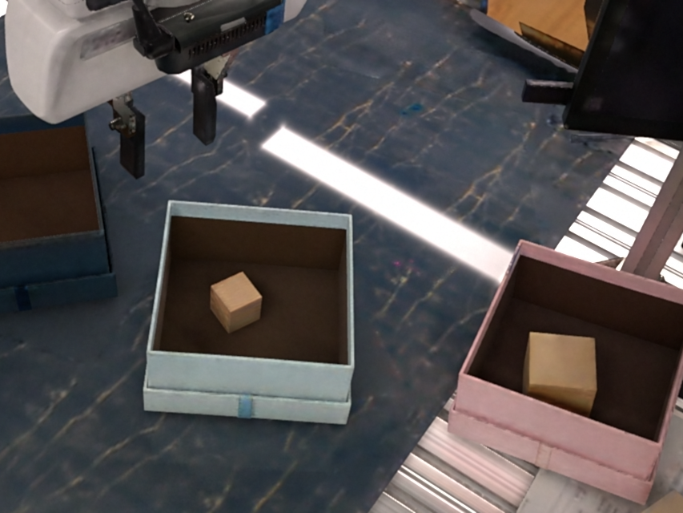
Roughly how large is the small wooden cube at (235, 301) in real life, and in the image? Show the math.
Physical span: about 4.0 cm
Opposite edges: (225, 279), (246, 324)
Span in pixels = sqrt((246 - 225)^2 + (324 - 279)^2) = 50 px
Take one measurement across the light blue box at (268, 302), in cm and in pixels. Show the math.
Physical span: about 14.9 cm
Opposite edges: (155, 294), (353, 308)
Span in pixels = sqrt((353 - 155)^2 + (308 - 294)^2) = 198 px
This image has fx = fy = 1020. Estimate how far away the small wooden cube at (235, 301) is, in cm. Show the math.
Depth = focal length * physical span / span in pixels = 1020 * 4.0 / 50 = 81.6 cm
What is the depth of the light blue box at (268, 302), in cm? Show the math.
Depth = focal length * physical span / span in pixels = 1020 * 14.9 / 198 = 76.8 cm
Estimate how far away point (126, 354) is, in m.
0.79
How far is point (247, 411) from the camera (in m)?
0.75
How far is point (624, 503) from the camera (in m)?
0.74
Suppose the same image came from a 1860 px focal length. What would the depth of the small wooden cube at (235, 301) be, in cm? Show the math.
Depth = focal length * physical span / span in pixels = 1860 * 4.0 / 50 = 148.8 cm
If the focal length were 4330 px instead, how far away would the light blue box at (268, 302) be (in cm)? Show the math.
Depth = focal length * physical span / span in pixels = 4330 * 14.9 / 198 = 325.8 cm
